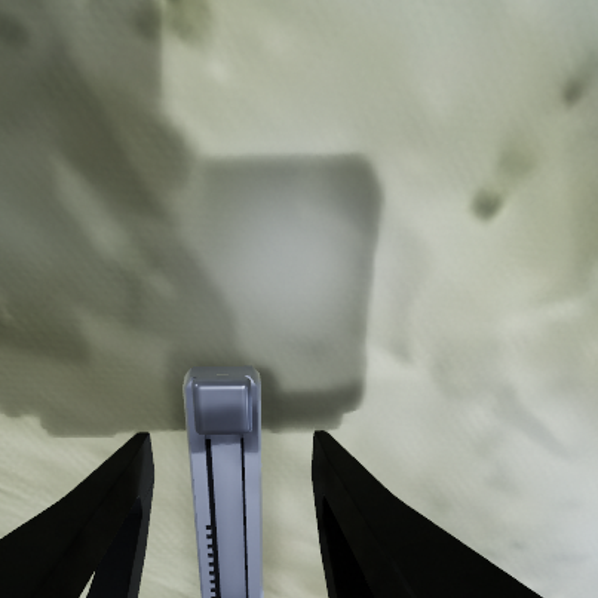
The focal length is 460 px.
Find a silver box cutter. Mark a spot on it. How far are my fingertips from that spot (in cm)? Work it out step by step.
Where the fingertips would meet: pixel (232, 451), depth ≈ 11.3 cm
Silver box cutter: pixel (211, 416), depth ≈ 12.5 cm
Ahead = object depth − fingertip depth = 12.5 − 11.3 = 1.2 cm
Right of the fingertips ≈ -0.6 cm
Down from the fingertips ≈ -0.6 cm
Distance = √(ahead² + right² + down²) = √(1.2² + (-0.6)² + (-0.6)²) = 1.5 cm
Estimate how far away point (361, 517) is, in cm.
7.0
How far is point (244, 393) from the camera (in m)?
0.122
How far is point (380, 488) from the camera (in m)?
0.078
